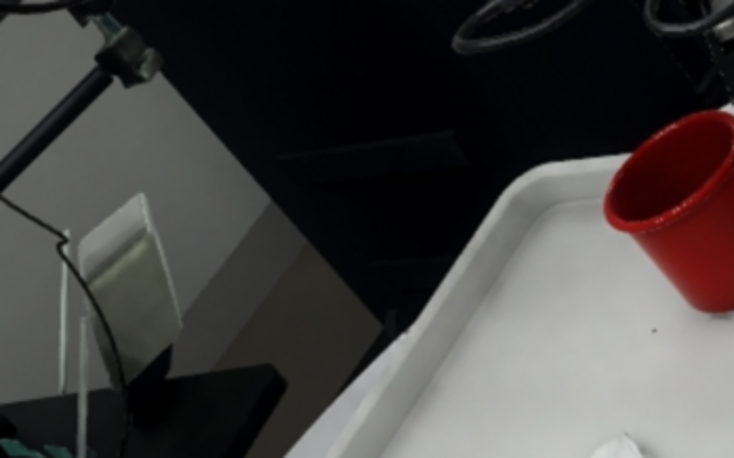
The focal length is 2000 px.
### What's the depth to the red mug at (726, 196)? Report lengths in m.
around 1.07 m

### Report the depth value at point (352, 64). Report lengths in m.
around 2.46 m

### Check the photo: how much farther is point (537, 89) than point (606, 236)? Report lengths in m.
around 1.09 m

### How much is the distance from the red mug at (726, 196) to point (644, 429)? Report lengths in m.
around 0.13 m

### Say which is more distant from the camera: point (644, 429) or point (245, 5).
point (245, 5)

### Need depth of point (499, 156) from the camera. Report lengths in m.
around 2.42 m

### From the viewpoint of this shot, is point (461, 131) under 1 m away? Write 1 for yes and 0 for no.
0

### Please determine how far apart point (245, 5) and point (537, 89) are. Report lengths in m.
around 0.40 m

